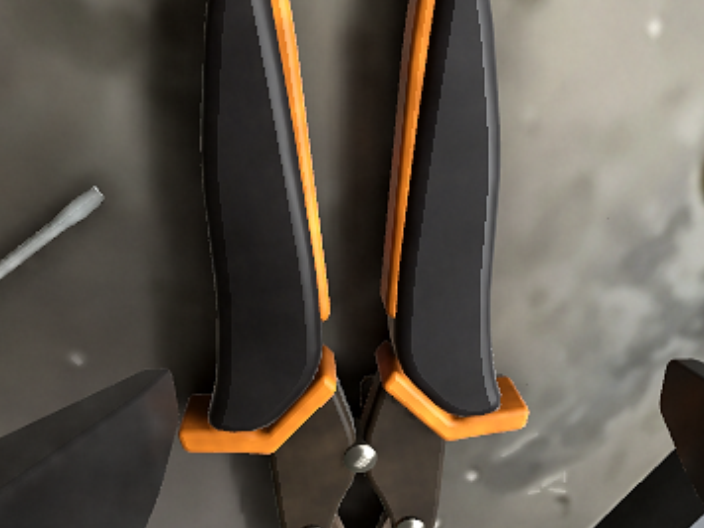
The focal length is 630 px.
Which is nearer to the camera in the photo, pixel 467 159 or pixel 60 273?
pixel 467 159

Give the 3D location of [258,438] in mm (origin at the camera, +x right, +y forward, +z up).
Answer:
(-26, 177, -50)

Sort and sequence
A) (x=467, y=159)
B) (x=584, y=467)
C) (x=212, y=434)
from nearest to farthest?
(x=467, y=159) < (x=212, y=434) < (x=584, y=467)

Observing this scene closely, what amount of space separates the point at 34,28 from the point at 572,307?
0.162 m

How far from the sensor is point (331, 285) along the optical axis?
0.188 m

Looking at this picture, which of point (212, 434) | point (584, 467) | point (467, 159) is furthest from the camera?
point (584, 467)

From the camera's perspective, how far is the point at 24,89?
16.6 cm

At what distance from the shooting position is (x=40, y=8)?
0.528ft

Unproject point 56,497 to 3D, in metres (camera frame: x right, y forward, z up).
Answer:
(-0.035, 0.075, -0.028)

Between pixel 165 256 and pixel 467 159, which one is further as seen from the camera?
pixel 165 256

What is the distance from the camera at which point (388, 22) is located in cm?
16.6

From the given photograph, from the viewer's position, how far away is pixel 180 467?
204mm

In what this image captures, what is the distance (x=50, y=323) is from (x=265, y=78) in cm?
9.5

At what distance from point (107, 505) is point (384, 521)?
0.428 feet

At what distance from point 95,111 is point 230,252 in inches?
1.92

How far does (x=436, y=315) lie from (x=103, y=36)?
10.5 centimetres

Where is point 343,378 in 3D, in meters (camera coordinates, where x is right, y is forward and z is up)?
(-0.003, 0.198, -0.037)

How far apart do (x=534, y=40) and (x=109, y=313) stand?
0.451 feet

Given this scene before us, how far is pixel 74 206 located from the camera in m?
0.171

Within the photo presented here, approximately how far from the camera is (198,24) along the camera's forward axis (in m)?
0.164

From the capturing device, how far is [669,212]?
0.616 feet

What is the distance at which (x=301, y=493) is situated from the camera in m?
0.190

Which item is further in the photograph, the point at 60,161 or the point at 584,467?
the point at 584,467
